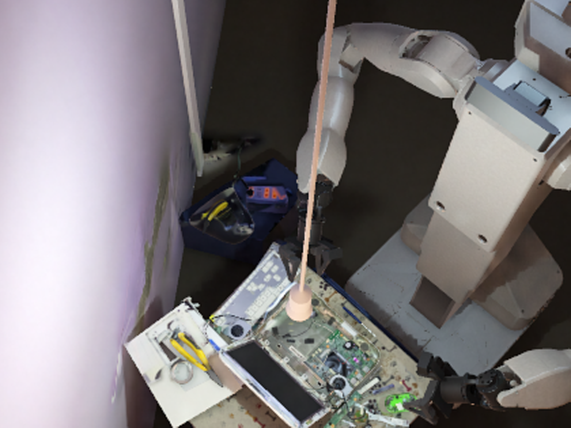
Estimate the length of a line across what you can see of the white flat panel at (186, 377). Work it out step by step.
Actual span ≈ 25.0 cm
Edges: (151, 326), (208, 408)
Span in the image = √((208 − 151)² + (408 − 326)²) = 100 px
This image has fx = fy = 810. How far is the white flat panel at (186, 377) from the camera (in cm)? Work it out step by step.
Depth = focal length × actual span / span in the image = 810 × 25.0 / 100 = 202.5 cm
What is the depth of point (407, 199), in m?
3.033
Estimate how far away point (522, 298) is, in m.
2.414
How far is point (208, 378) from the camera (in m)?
1.962
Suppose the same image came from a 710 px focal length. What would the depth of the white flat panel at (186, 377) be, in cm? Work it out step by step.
Depth = focal length × actual span / span in the image = 710 × 25.0 / 100 = 177.5 cm
